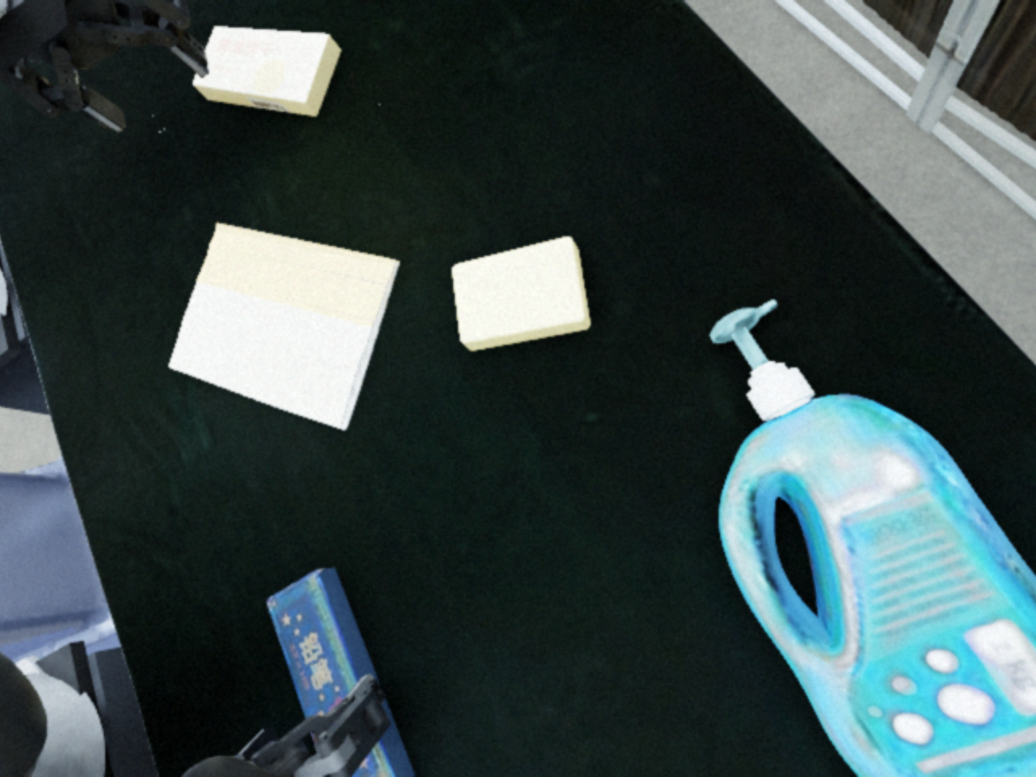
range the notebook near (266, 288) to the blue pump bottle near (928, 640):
555 millimetres
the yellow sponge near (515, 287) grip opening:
71 millimetres
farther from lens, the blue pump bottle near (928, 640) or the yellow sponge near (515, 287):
the yellow sponge
